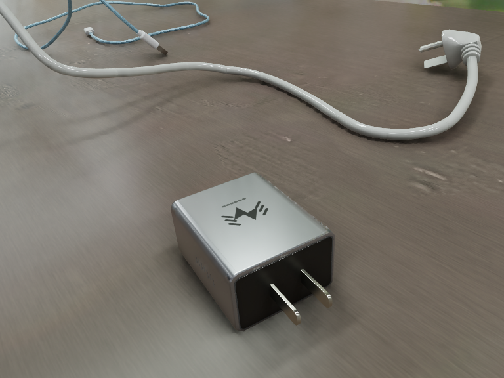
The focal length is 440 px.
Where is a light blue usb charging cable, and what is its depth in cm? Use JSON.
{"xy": [141, 35], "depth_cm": 43.8}
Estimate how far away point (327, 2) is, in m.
0.63
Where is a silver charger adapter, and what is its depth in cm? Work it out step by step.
Pixel: (254, 224)
Edge pixels: (198, 276), (329, 229)
Size in the image = sqrt((329 - 198)**2 + (276 - 229)**2) = 139 px
True size ~ 5.3 cm
Distance = focal length * true size / size in the image = 440 * 5.3 / 139 = 16.8 cm
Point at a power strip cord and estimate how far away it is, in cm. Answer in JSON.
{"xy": [51, 63], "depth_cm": 28.9}
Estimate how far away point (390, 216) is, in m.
0.20
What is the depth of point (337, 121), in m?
0.29
